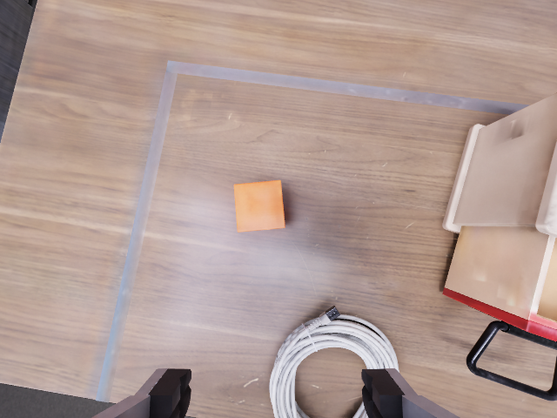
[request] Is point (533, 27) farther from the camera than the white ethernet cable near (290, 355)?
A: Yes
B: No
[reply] A
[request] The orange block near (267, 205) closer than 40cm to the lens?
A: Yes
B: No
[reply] A
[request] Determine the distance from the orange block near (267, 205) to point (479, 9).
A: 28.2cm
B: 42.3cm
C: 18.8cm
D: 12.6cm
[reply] B
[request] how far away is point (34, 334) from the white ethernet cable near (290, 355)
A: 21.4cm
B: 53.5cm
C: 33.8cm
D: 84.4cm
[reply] C
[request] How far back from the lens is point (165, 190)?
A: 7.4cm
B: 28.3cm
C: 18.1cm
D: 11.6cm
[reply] B
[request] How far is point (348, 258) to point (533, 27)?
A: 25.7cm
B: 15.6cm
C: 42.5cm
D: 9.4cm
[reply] C
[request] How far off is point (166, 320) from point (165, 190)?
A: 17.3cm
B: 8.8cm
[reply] A
